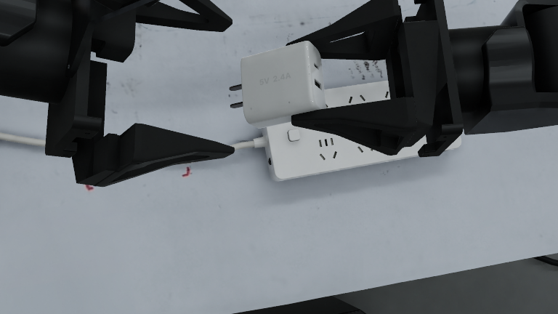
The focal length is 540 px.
I need to know which is nearer the camera, point column 255, row 290 or the white usb wall charger at column 291, row 92. Should be the white usb wall charger at column 291, row 92.
Which of these is closer to the viewer: point column 176, row 251 or point column 452, row 294? Point column 176, row 251 is closest.
How far into the scene is point column 381, row 293, counting from the camera in cm? Maybe 123cm.
Looking at this photo, what's the depth of point column 371, row 129 in cm? About 38cm from the camera.
